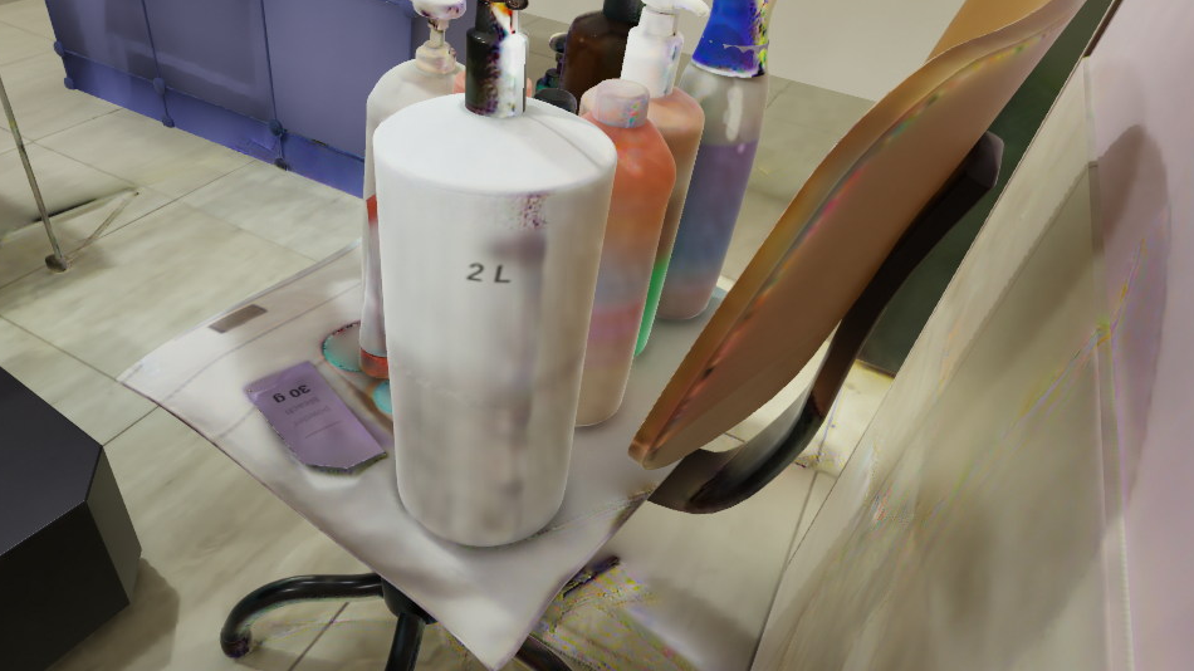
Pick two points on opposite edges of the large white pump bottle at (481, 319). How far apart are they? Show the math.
Real span: about 10.7 cm
Edges: (384, 319), (590, 319)
Span in pixels = 590 - 384 = 206 px
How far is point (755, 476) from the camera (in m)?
0.50
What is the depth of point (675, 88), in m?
0.50
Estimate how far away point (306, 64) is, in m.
1.73
